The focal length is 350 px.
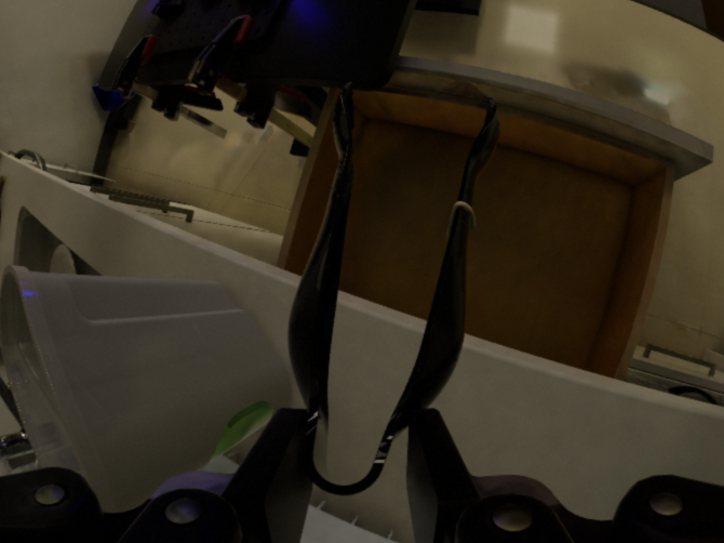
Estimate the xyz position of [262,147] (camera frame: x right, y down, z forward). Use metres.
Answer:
(-0.408, -0.498, 1.312)

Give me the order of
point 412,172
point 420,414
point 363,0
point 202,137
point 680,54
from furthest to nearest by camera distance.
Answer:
point 202,137 → point 680,54 → point 412,172 → point 363,0 → point 420,414

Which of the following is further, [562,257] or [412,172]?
[412,172]

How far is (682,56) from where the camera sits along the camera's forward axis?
0.73 m

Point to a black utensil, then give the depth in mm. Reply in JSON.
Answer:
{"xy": [319, 270], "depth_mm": 88}

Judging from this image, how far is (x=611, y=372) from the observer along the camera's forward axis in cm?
27.7

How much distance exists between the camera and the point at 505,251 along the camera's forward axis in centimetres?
38.6

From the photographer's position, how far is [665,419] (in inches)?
7.37

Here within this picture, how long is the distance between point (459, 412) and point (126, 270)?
415mm

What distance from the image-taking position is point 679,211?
31.23 inches

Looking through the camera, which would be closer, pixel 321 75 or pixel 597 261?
pixel 321 75

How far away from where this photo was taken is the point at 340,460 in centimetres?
27.9

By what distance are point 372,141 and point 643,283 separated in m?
0.37

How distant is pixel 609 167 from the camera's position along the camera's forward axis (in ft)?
1.02

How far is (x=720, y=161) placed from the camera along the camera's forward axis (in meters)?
0.71

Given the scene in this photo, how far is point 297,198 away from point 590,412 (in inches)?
13.79

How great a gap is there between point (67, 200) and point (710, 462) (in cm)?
93.9

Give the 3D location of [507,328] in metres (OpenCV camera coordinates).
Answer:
(0.172, 0.069, 0.386)
